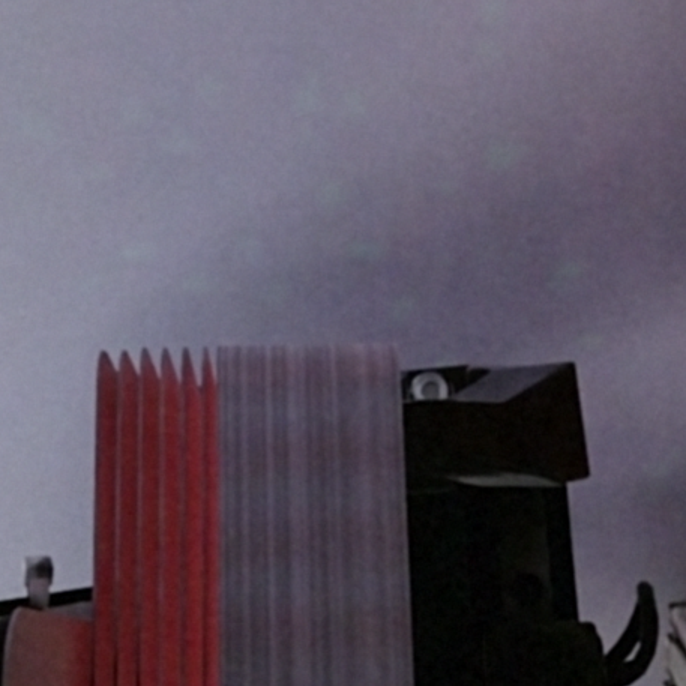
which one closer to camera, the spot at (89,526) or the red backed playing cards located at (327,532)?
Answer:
The red backed playing cards located at (327,532)
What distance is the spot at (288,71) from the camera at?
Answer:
Approximately 59.0 centimetres
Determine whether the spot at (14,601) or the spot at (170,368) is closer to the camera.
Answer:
The spot at (170,368)
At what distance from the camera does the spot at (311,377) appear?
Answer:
Approximately 9.0 centimetres
